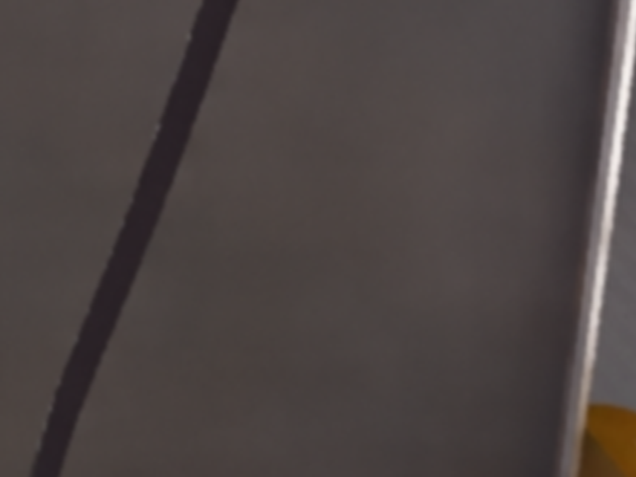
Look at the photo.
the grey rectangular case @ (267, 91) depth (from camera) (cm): 7.1
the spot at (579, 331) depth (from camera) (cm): 7.7
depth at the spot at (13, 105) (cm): 7.1
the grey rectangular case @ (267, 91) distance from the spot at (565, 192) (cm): 2.5
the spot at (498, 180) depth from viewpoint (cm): 7.5
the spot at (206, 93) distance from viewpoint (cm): 7.1
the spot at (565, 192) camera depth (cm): 7.5
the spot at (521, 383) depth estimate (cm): 8.2
